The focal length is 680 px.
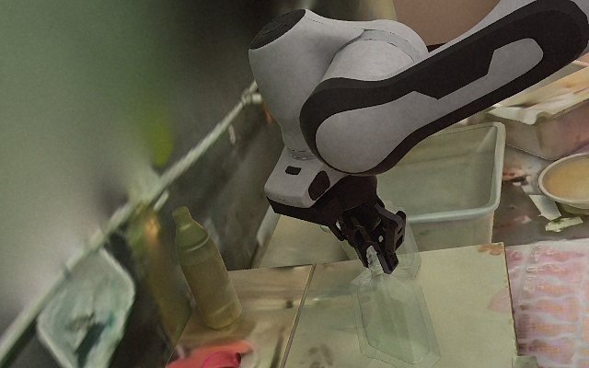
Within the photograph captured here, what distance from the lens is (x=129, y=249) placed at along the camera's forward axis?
116.9cm

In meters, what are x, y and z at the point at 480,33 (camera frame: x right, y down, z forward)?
(0.146, -0.118, 0.534)

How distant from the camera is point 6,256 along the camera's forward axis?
2.981 ft

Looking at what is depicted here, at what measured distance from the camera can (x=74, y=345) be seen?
100.1 cm

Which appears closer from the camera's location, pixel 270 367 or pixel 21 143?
pixel 21 143

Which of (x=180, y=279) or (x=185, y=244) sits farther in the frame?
(x=180, y=279)

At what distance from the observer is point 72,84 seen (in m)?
1.099

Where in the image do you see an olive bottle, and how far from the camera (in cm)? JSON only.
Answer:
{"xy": [205, 293], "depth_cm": 118.4}

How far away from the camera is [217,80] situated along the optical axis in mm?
1611

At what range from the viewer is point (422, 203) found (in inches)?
58.28

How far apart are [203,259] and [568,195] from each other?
0.780 m

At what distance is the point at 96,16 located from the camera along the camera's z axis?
119.3 cm

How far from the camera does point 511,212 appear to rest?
151.0 cm

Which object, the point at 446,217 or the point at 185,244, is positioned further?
the point at 446,217

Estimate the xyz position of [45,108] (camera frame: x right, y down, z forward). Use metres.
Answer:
(-0.377, -0.115, 1.029)

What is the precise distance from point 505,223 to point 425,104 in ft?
3.261

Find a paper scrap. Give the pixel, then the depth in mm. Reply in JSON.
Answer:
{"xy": [548, 210], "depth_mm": 1471}

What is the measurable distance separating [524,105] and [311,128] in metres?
1.125

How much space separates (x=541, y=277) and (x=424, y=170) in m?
0.410
